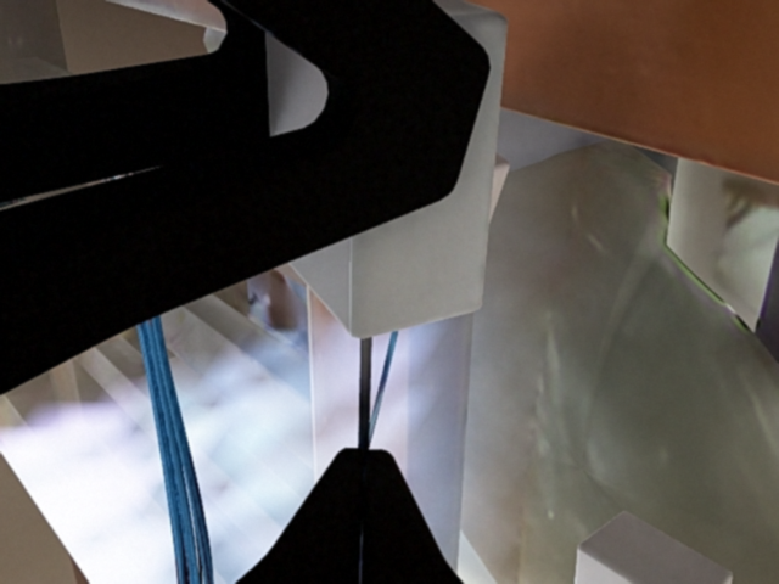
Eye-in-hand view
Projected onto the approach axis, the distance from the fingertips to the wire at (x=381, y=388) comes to nine centimetres.
